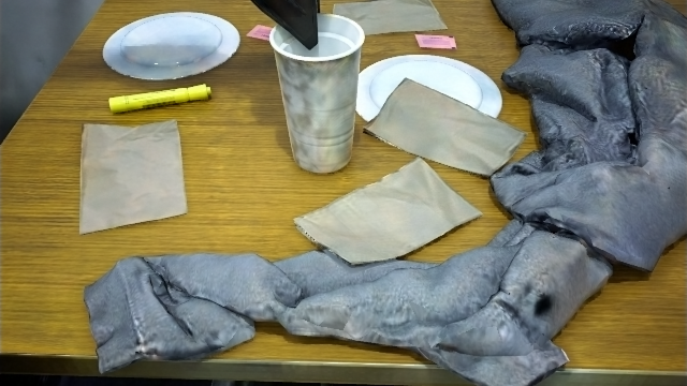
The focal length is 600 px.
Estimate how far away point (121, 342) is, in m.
0.47
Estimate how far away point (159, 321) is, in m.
0.47
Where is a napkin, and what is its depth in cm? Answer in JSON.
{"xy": [116, 160], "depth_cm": 65.9}
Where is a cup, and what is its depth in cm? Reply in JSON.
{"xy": [321, 139], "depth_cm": 60.4}
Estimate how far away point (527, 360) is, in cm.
45.8
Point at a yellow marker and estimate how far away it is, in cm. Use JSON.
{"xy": [121, 105], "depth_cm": 71.5}
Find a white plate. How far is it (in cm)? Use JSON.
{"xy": [129, 55], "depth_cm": 80.6}
